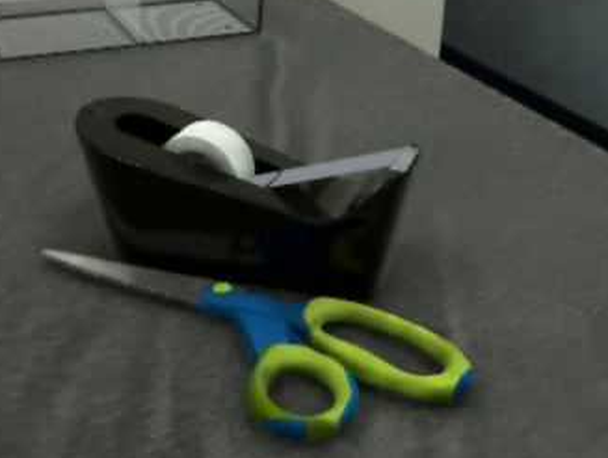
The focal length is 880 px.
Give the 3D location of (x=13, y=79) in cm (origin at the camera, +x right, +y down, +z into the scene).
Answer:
(-20.9, -10.8, 64.4)

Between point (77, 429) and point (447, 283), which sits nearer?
point (77, 429)

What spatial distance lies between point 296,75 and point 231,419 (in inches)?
14.77

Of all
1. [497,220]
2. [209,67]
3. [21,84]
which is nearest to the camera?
[497,220]

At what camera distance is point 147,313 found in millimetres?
388

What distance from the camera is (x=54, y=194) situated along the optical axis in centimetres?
48.7

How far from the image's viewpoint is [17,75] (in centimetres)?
65.4

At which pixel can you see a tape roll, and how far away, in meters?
(229, 148), 0.399 meters

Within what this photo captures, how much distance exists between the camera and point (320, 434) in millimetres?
315

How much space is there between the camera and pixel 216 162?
39.8cm

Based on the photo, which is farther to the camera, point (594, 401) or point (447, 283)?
point (447, 283)

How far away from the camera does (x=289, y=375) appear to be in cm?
34.8

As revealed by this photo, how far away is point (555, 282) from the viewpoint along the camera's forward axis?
418mm

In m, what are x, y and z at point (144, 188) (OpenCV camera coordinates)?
(-0.071, -0.018, 0.392)

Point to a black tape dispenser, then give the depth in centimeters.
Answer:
(348, 257), 38.3 centimeters

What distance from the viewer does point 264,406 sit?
1.047 feet

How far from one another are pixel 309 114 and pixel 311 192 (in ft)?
0.67

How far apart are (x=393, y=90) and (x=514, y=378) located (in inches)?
13.08

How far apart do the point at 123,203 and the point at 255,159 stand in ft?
0.21
